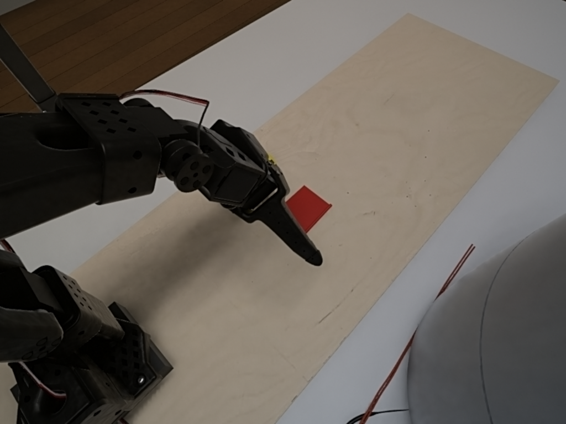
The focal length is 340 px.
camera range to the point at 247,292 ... 339 mm.
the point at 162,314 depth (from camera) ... 331 mm.
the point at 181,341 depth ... 318 mm.
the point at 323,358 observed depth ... 307 mm.
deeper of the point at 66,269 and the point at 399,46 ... The point at 399,46.
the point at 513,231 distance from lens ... 375 mm.
